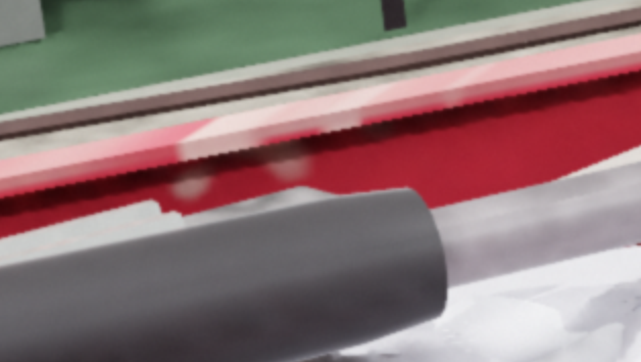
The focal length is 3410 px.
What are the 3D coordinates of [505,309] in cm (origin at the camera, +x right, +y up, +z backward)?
(2.4, -1.7, -44.6)

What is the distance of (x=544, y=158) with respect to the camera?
1.762 feet

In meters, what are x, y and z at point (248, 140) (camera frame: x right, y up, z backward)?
(-0.011, 0.006, -0.517)

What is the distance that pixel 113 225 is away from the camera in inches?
19.71

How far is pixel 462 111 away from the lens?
0.531 metres

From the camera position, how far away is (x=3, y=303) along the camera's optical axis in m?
0.404

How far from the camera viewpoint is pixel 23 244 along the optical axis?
1.627 ft

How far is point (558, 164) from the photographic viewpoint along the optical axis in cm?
53.8

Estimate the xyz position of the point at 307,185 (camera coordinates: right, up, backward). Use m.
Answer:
(-0.002, -0.001, -0.528)

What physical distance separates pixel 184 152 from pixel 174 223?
0.021 m

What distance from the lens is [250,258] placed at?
0.413 m

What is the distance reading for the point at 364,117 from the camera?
520mm

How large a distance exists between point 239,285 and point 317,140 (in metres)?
0.117

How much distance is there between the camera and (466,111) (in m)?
0.531
